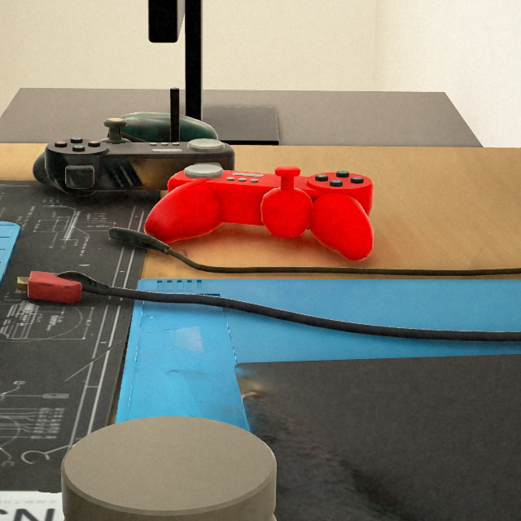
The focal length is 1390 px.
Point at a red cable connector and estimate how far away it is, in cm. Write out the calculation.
Position in the image: (38, 282)
Opposite edges: (17, 286), (108, 286)
Apparent span = 108 − 17 = 91 px
Real span ≈ 5.9 cm
Distance from the camera = focal length × real span ÷ apparent span = 1390 × 5.9 ÷ 91 = 90.1 cm
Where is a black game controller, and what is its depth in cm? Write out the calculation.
Position in the image: (75, 156)
Opposite edges: (34, 162), (231, 146)
Apparent span = √((231 − 34)² + (162 − 146)²) = 198 px
Real span ≈ 16.0 cm
Distance from the camera = focal length × real span ÷ apparent span = 1390 × 16.0 ÷ 198 = 112.3 cm
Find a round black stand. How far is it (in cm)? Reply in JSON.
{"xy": [174, 111], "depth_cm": 119.8}
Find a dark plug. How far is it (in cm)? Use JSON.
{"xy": [129, 235], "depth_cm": 99.2}
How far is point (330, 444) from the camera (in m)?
0.685
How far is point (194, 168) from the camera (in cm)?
103.4
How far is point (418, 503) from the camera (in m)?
0.629
